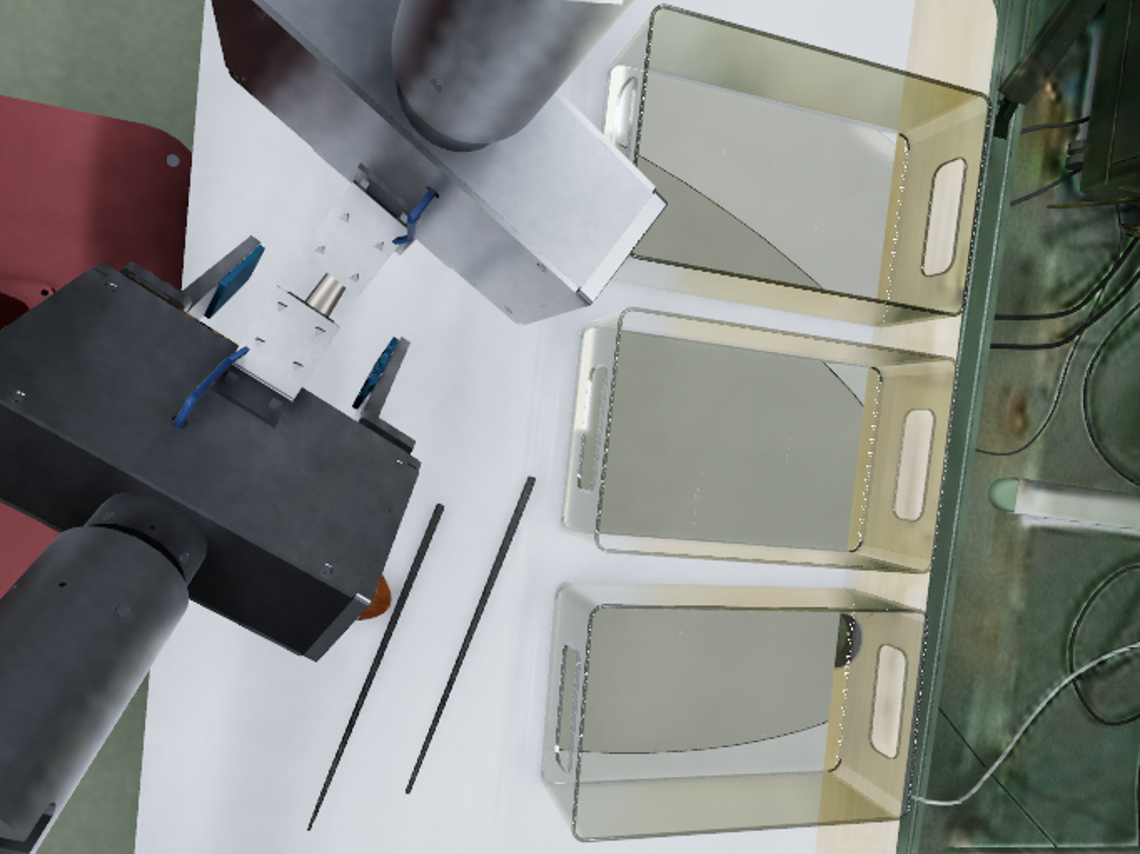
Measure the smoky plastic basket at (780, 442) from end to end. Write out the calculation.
Real size ≈ 27.4 cm
Endpoints: (569, 424), (947, 466)
Apparent size = √((947 − 569)² + (466 − 424)²) = 380 px
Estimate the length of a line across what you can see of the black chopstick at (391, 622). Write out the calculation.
Real size ≈ 23.7 cm
Endpoints: (307, 829), (441, 503)
Apparent size = √((441 − 307)² + (829 − 503)²) = 352 px
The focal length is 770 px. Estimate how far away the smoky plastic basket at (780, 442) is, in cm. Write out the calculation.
Distance = focal length × real size / apparent size = 770 × 27.4 / 380 = 55.5 cm
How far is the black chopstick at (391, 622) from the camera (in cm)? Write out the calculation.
Distance = focal length × real size / apparent size = 770 × 23.7 / 352 = 51.8 cm
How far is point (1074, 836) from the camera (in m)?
1.503
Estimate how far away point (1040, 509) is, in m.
1.413
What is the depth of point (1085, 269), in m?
1.449
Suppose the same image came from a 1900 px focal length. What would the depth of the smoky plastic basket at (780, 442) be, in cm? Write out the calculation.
Distance = focal length × real size / apparent size = 1900 × 27.4 / 380 = 137.0 cm
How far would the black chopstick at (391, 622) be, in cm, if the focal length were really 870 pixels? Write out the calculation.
Distance = focal length × real size / apparent size = 870 × 23.7 / 352 = 58.6 cm
